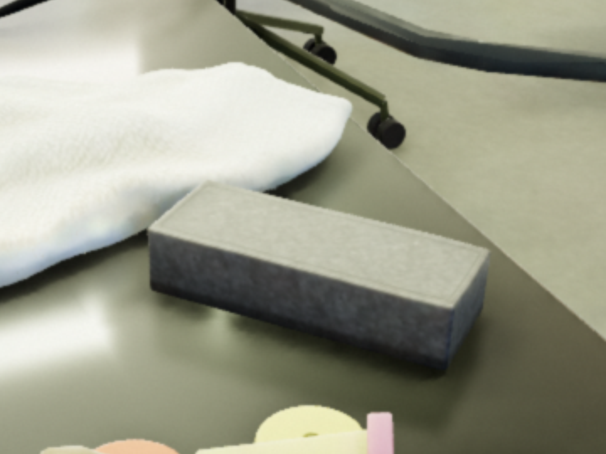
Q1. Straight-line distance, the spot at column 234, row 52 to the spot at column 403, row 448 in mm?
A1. About 368 mm

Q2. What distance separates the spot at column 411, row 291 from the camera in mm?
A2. About 452 mm

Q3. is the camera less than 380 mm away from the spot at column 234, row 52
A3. No

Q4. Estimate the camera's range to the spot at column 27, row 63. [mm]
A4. About 703 mm

